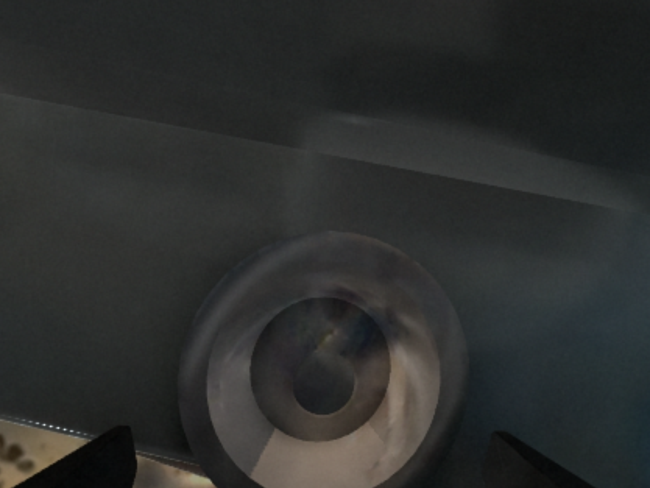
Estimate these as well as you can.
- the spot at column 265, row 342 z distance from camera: 5.0 in.
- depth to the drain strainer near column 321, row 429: 4.8 in.
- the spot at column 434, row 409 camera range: 4.0 in.
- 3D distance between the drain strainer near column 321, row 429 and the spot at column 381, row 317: 1.4 in.
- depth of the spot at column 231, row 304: 4.0 in.
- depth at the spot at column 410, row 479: 3.8 in.
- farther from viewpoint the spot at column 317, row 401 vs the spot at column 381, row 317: The spot at column 381, row 317.
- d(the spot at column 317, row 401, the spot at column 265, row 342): 1.3 in.
